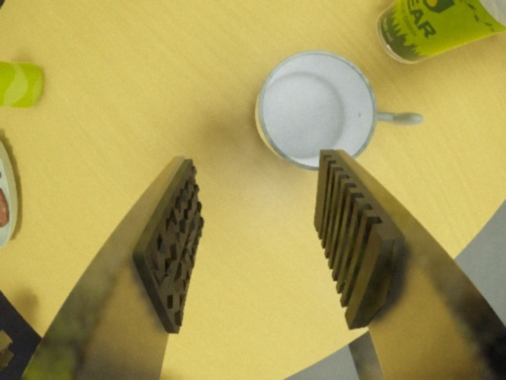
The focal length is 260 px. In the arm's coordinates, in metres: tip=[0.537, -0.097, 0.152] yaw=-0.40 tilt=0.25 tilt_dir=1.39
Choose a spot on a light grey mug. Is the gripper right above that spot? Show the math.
Light grey mug: at (322, 117)
Spot straight below the gripper: (264, 144)
Error right in the image ≈ 0.058 m
Error up in the image ≈ 0.025 m
Image right, in the arm's axes = (cos(yaw), sin(yaw)) = (cos(-0.40), sin(-0.40)) = (0.921, -0.389)
Image up, in the arm's axes = (-sin(yaw), cos(yaw)) = (0.389, 0.921)
Move = error right · image right + error up · image up = 0.058 · (0.921, -0.389) + 0.025 · (0.389, 0.921) = (0.063, 0.000) m
Target = tip + move = (0.537, -0.097) + (0.063, 0.000) = (0.600, -0.097) m
Distance to move = √(0.063² + 0.000²) = 0.063 m
Lined up (within 0.02 m)? 0.063 ≥ 0.02, so no
